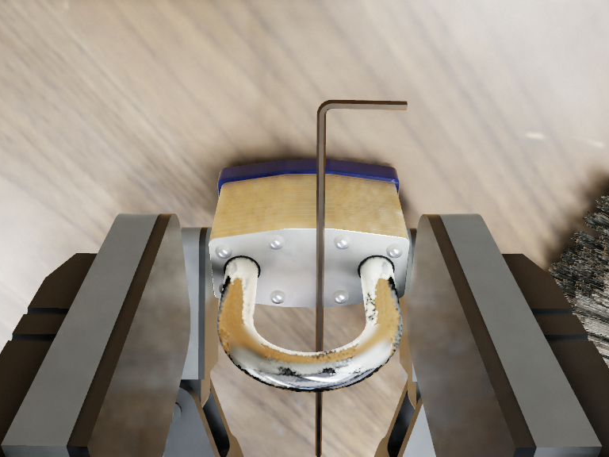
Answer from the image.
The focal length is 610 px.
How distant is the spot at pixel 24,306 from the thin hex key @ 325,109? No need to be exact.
~14 cm
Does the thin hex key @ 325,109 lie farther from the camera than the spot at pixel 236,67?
No
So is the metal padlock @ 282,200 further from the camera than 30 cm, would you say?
No
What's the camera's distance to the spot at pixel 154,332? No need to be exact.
~7 cm
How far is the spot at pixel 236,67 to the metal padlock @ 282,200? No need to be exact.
~4 cm
